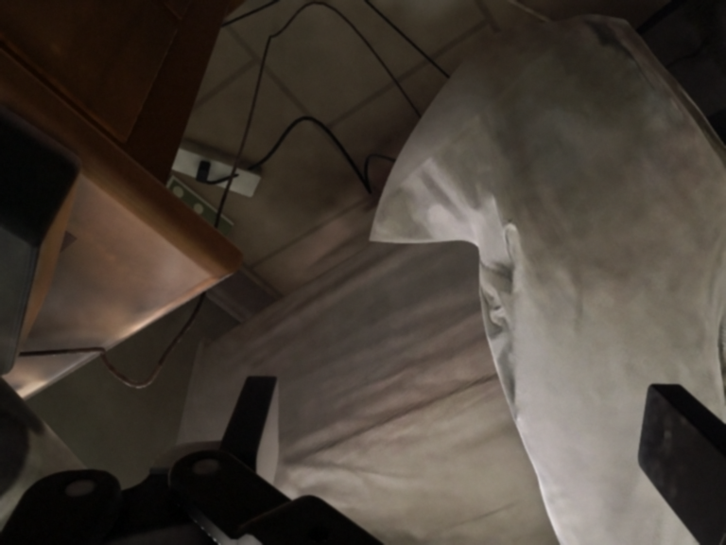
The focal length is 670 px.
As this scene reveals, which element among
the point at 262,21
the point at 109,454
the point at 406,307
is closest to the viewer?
the point at 406,307

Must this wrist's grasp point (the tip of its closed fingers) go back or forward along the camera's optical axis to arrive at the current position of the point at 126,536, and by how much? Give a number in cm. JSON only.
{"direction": "back", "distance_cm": 6.8}

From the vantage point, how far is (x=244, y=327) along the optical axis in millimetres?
883

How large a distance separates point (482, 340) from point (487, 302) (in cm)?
16.8

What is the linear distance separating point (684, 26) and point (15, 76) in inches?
19.71

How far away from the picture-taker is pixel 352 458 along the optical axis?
625 mm

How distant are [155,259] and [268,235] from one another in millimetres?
815

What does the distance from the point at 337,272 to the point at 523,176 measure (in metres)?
0.43

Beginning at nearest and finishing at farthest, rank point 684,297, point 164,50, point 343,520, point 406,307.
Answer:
1. point 343,520
2. point 684,297
3. point 164,50
4. point 406,307

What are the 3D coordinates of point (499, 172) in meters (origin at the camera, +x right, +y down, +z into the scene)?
(0.085, -0.062, 0.419)

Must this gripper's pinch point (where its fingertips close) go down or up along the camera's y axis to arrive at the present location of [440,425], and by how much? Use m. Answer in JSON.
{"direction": "down", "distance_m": 0.102}

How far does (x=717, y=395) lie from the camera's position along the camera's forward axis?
0.43 metres

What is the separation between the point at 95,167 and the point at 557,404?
1.020 ft

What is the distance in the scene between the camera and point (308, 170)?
1.14 m

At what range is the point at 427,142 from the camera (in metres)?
0.50

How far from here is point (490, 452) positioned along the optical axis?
22.79 inches

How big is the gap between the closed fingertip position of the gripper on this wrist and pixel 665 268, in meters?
0.25

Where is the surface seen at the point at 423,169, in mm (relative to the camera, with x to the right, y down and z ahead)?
(46, -77, 504)

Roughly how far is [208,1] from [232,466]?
66.8 cm

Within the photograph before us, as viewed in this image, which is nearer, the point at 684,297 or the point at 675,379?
the point at 684,297

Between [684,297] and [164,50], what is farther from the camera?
[164,50]

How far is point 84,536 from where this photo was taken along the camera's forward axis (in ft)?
0.31

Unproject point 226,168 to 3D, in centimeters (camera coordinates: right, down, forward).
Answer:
(-22.3, -16.9, 109.7)

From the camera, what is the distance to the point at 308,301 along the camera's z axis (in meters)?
0.82

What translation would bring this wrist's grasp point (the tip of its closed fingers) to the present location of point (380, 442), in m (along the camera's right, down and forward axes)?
(-0.007, 0.123, 0.441)

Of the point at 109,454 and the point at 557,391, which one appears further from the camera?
the point at 109,454

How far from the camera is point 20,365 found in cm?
49.6
